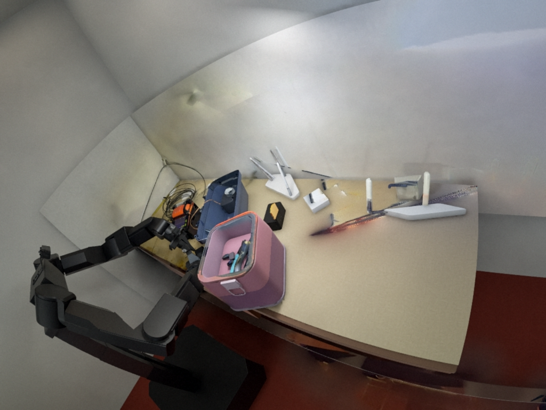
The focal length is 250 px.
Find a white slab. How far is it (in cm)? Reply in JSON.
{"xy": [285, 182], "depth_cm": 102.9}
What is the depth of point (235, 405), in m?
1.026
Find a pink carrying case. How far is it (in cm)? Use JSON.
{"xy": [271, 281], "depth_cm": 71.0}
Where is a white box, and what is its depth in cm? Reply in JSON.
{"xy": [318, 196], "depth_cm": 97.7}
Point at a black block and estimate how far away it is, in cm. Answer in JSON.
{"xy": [273, 220], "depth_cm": 95.8}
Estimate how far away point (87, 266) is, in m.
0.904
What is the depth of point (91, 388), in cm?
122.4
